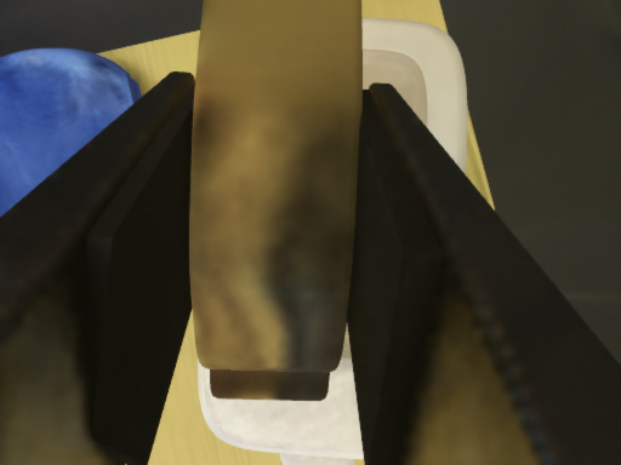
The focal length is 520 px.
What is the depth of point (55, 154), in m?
0.380
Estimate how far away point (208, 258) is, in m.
0.072
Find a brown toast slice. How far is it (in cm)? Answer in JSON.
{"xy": [292, 251], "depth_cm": 7.2}
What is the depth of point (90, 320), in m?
0.042
